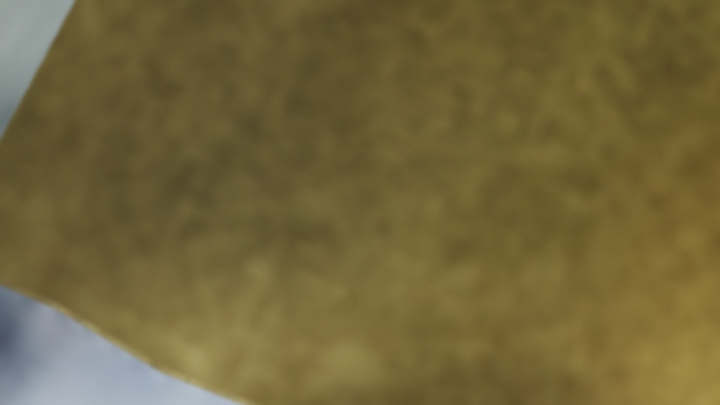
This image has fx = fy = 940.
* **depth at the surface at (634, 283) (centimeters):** 15.1
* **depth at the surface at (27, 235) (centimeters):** 14.6
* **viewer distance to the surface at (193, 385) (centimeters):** 14.5
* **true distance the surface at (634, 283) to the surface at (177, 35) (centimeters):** 8.4
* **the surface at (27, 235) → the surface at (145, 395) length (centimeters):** 3.1
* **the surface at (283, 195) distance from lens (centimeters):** 15.0
